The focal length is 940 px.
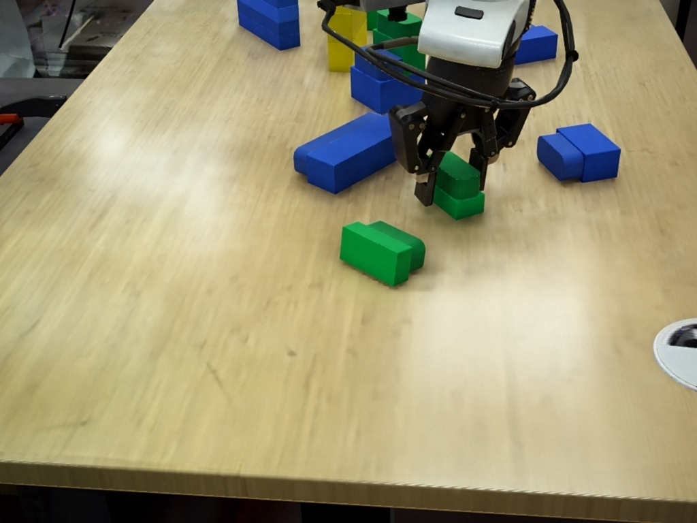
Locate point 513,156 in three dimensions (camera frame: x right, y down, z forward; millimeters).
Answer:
(171, -109, 972)

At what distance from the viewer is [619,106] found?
1.068 metres

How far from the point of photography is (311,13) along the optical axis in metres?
1.369

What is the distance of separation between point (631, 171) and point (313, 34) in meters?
0.538

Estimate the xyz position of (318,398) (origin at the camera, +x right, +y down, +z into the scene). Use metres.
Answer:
(-0.022, 0.097, 0.667)

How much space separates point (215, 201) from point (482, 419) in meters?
0.384

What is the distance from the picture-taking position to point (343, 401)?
0.663 metres

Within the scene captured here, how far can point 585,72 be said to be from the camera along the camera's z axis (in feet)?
3.789

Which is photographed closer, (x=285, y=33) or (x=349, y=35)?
(x=349, y=35)

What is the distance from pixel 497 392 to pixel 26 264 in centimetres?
42.9

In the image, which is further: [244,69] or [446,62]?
[244,69]

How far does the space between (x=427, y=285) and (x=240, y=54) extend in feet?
1.910

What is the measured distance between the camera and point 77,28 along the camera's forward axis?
203.6 centimetres

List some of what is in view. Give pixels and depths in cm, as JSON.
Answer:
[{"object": "green block", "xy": [376, 247], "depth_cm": 77.6}, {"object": "blue building block", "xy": [269, 37], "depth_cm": 126.0}, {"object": "grommet cap", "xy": [681, 367], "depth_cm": 68.0}]

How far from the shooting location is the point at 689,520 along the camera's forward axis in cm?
58.6

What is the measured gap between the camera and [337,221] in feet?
2.858

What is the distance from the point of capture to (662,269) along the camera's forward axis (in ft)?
2.594
